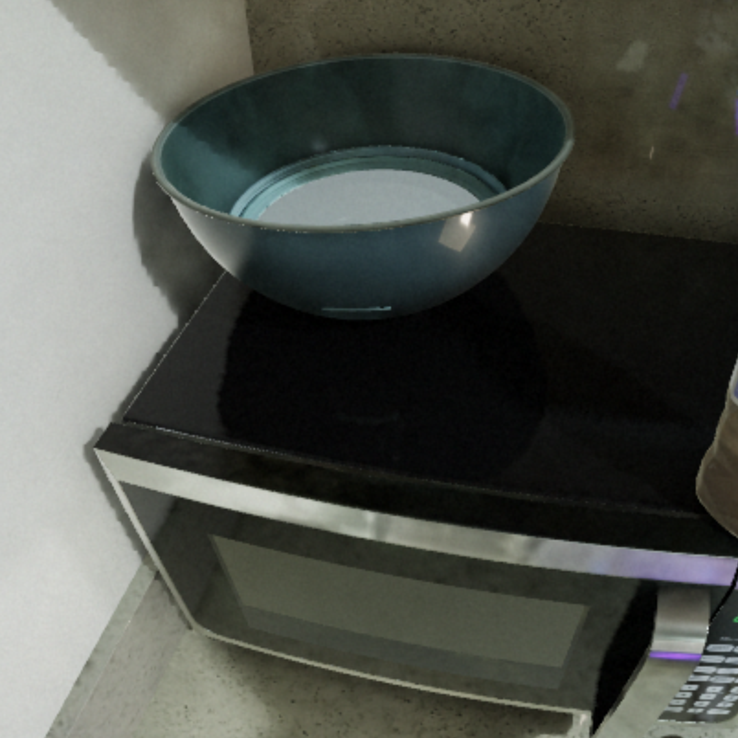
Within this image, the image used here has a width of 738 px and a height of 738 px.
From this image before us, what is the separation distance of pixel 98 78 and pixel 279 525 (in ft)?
1.011

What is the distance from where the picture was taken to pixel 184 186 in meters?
0.497

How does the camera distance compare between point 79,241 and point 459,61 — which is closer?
point 79,241

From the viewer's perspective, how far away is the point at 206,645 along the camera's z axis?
2.030ft

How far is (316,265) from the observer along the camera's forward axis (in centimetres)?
39.5

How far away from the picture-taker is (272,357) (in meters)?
0.488

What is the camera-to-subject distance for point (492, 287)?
1.733 feet

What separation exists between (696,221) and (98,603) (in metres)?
0.619

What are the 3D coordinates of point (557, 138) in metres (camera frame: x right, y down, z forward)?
(0.134, -0.160, 0.472)

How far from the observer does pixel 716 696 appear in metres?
0.440

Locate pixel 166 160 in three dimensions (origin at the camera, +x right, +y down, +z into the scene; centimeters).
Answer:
(-14.3, -14.5, 47.1)

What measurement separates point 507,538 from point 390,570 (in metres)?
0.080

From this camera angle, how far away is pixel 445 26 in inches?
21.96

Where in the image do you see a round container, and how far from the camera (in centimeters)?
(384,96), 59.4 centimeters

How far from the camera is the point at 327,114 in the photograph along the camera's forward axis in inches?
23.58

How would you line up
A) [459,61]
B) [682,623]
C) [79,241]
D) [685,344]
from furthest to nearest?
[459,61], [685,344], [79,241], [682,623]

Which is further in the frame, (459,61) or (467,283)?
(459,61)

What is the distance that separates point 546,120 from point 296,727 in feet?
1.744
